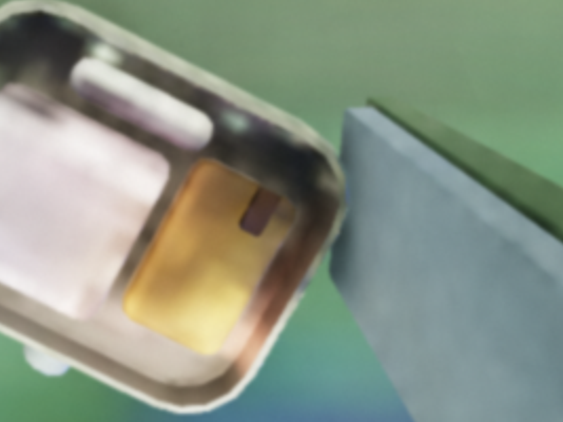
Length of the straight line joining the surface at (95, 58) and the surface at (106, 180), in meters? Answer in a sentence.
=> A string stretched from the surface at (95, 58) to the surface at (106, 180) would measure 0.015 meters.
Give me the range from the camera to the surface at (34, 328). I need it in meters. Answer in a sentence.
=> The distance between the lens and the surface at (34, 328) is 0.079 meters.
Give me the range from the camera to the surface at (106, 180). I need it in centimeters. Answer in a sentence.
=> Measured from the camera, the surface at (106, 180) is 7.5 centimeters away.
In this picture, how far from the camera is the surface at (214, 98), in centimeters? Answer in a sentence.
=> Looking through the camera, the surface at (214, 98) is about 7.9 centimeters away.
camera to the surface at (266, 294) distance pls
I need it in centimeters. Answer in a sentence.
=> The surface at (266, 294) has a depth from the camera of 8.6 centimeters.
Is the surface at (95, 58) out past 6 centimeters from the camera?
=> Yep.
